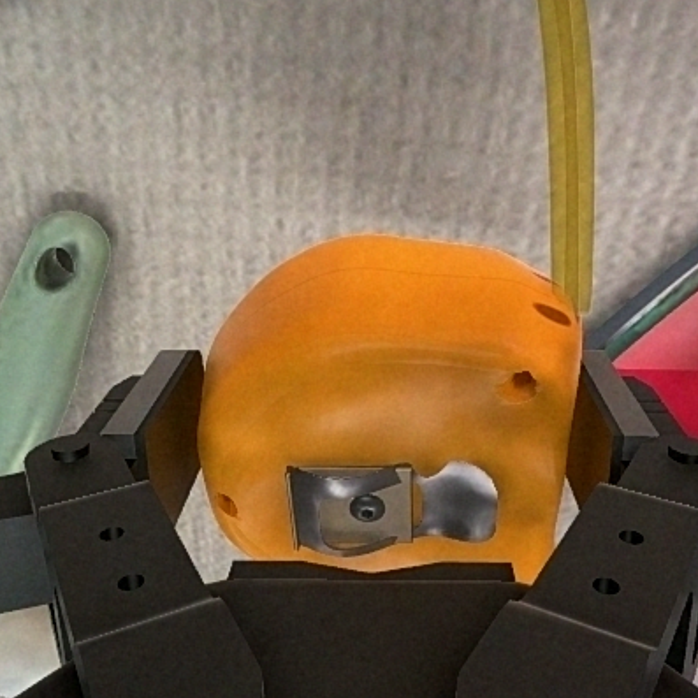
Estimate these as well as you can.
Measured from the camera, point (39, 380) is 25 centimetres away.
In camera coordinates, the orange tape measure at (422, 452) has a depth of 13 centimetres.
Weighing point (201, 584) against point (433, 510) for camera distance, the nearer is point (201, 584).
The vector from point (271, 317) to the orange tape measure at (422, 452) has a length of 3 centimetres.
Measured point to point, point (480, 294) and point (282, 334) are 3 centimetres apart.
